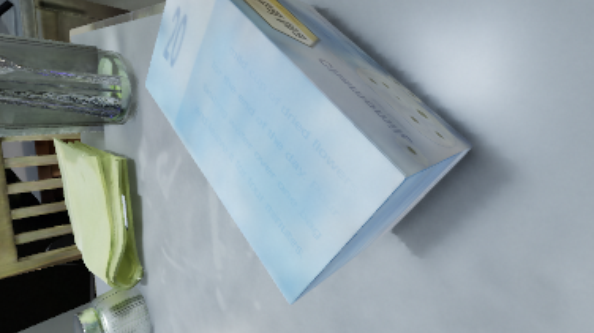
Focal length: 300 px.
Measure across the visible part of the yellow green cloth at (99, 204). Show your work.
Actual size ≈ 20.2 cm
Opposite edges: (89, 145), (115, 288)
Size in the image = √((115 - 89)² + (288 - 145)²) = 145 px
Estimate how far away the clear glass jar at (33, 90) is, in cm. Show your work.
Actual size ≈ 8.0 cm
Opposite edges: (33, 41), (33, 127)
Size in the image = 127 - 41 = 86 px
Depth = focal length · actual size / size in the image = 300 · 8.0 / 86 = 27.9 cm
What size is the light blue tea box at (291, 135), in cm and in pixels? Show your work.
Actual size ≈ 13.2 cm
Opposite edges: (164, 8), (388, 231)
Size in the image = √((388 - 164)² + (231 - 8)²) = 316 px
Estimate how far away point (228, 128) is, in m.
0.11
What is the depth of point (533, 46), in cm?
12.2
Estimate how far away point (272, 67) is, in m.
0.10
